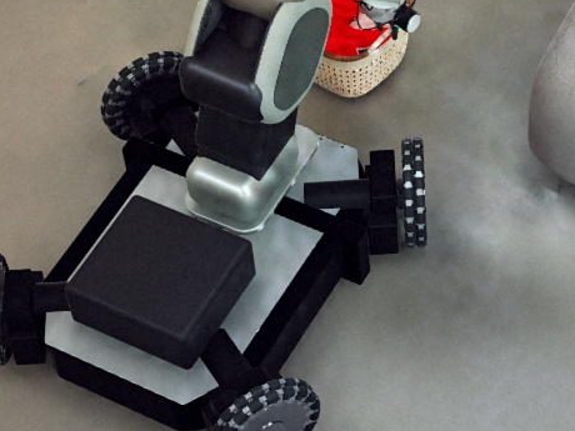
depth of the laundry basket @ (348, 65)
Answer in a sentence.
Answer:
That's 4.2 metres.
How far away from the viewer does pixel (375, 91) sit? Tell me briefly.
Answer:
4.3 metres or so.
How far off is pixel (399, 304) from whoever took this picture? Answer in a sentence.
Answer:
That's 4.0 metres.
